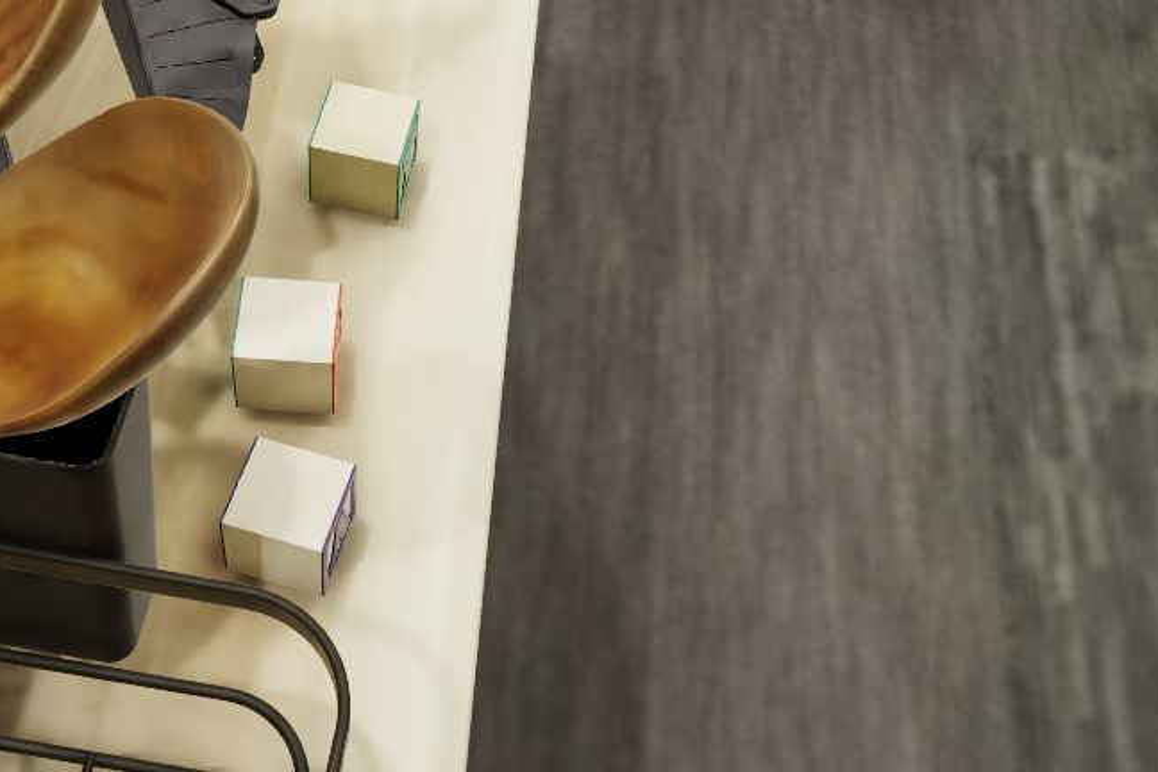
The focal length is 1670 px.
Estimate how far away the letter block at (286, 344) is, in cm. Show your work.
Physical size ≈ 4.0 cm
Endpoints: (282, 410), (290, 280)
Apparent size = sqrt((290 - 282)^2 + (410 - 280)^2) = 130 px
Depth = focal length * physical size / apparent size = 1670 * 4.0 / 130 = 51.4 cm
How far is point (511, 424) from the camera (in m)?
1.513
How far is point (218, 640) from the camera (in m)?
0.473
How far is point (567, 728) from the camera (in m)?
1.366
